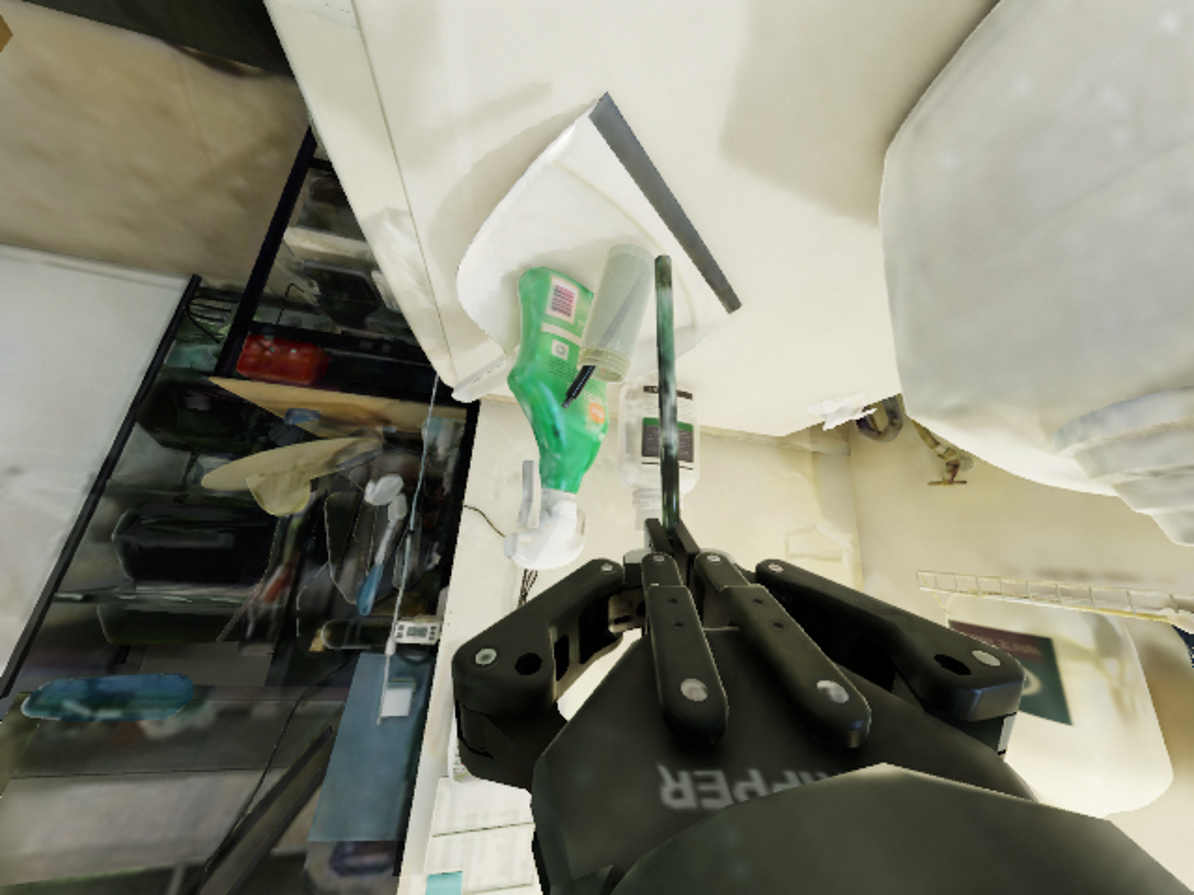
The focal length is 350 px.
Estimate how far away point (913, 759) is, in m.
0.06
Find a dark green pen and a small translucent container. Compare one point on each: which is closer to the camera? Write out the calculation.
Dark green pen: pixel (668, 427), depth: about 16.0 cm
Small translucent container: pixel (624, 289), depth: about 27.9 cm
Compare the depths: 16.0 < 27.9
Closer: dark green pen
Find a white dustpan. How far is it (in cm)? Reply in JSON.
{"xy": [577, 215], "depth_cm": 27.3}
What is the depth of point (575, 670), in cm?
10.3
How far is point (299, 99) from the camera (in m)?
1.10
